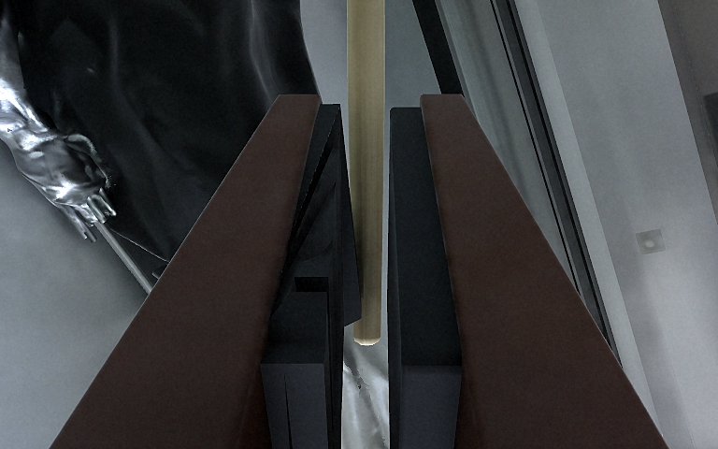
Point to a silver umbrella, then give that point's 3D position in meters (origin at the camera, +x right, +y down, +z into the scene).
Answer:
(63, 166), at (-0.205, -0.040, 0.415)

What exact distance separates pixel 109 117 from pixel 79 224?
0.095 m

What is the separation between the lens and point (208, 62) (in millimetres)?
398

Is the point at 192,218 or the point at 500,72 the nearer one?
the point at 192,218

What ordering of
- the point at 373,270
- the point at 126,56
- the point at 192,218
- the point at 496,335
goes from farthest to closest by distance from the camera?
the point at 192,218 → the point at 126,56 → the point at 373,270 → the point at 496,335

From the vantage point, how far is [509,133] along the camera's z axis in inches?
46.82

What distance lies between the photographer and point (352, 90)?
0.237ft

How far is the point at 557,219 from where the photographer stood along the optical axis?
1.486 m

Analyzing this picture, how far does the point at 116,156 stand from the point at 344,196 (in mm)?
416

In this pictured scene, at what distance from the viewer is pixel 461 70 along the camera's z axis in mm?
896

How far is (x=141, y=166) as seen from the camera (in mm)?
426

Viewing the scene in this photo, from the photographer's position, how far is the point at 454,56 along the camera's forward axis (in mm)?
879

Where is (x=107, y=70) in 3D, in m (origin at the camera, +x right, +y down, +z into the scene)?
(-0.168, -0.103, 0.401)

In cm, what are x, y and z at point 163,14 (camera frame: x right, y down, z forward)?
(-12.5, -13.4, 38.3)

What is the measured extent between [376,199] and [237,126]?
1.233 feet

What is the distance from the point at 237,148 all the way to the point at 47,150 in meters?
0.131

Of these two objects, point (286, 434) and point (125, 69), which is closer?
point (286, 434)

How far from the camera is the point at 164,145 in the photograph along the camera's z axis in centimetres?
39.7
